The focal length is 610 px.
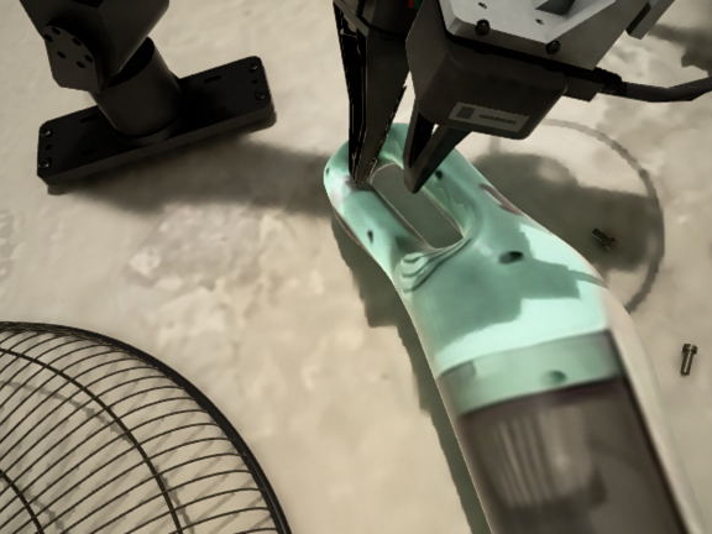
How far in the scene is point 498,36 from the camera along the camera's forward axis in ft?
0.567

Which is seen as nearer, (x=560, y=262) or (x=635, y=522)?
(x=635, y=522)

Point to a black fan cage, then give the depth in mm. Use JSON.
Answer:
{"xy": [151, 362], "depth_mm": 409}

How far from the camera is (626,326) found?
0.956 feet

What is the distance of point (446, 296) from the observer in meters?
0.299

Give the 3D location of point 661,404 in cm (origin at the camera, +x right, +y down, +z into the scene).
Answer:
(14.6, 6.6, 28.2)

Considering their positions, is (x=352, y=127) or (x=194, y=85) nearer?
(x=352, y=127)

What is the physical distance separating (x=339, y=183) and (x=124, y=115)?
20.1 centimetres

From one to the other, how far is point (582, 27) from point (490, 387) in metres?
0.157

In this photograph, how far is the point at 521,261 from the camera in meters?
0.297

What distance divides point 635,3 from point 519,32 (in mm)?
33

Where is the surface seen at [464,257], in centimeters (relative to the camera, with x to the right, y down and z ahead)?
(5.6, -0.5, 31.0)

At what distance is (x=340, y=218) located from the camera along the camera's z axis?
1.268ft

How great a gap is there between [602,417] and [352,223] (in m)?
0.187

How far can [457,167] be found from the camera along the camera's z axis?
0.377m

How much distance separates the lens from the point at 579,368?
264mm

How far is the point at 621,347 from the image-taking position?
0.915 feet

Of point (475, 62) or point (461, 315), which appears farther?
point (461, 315)
